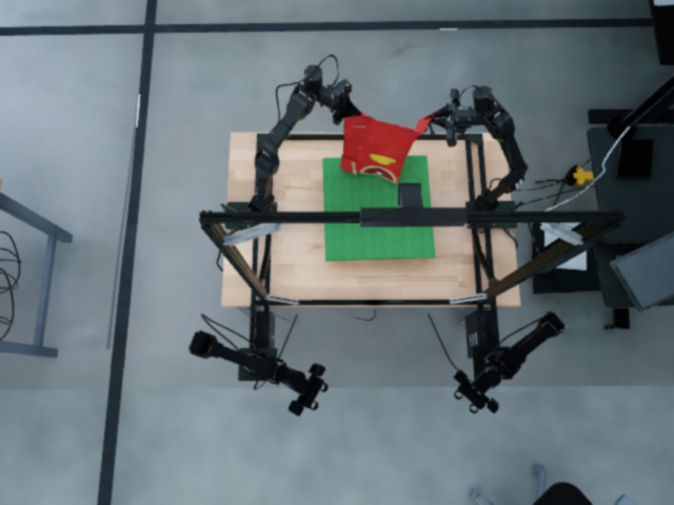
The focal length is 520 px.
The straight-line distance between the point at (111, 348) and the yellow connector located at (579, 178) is 2.8 metres.
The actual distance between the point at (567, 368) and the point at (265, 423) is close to 1.6 metres.
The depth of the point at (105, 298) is 2.9 metres.
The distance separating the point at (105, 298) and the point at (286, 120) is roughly 1.7 metres.
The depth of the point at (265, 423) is 2.7 metres.
